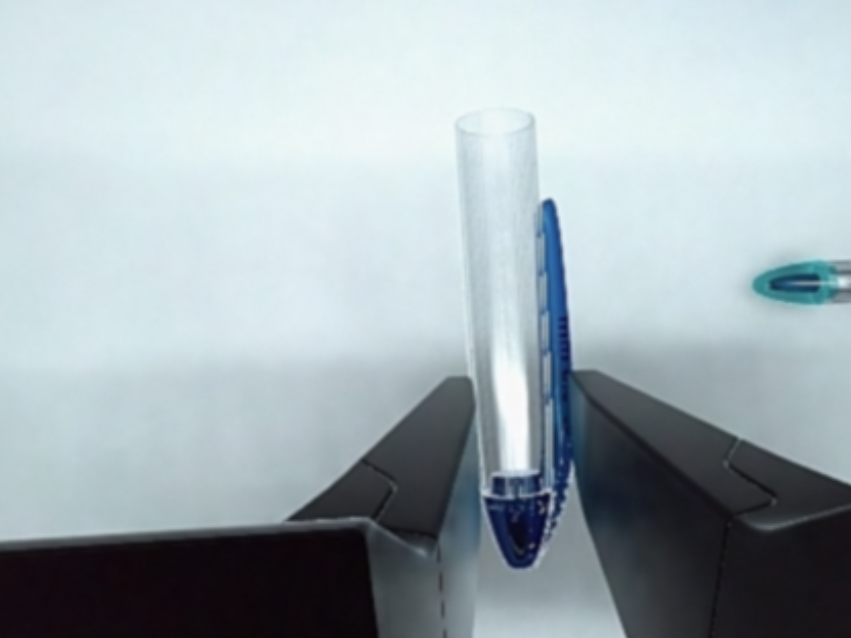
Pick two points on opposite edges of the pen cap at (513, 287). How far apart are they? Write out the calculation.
Physical size ≈ 6.4 cm
Opposite edges: (500, 108), (535, 565)
Size in the image = √((535 − 500)² + (565 − 108)²) = 458 px
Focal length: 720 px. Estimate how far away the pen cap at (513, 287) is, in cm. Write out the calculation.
Distance = focal length × physical size / size in the image = 720 × 6.4 / 458 = 10.1 cm
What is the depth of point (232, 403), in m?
0.16
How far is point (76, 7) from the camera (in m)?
0.15
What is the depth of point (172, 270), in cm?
16.0
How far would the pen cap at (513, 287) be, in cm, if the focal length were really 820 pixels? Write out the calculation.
Distance = focal length × physical size / size in the image = 820 × 6.4 / 458 = 11.5 cm
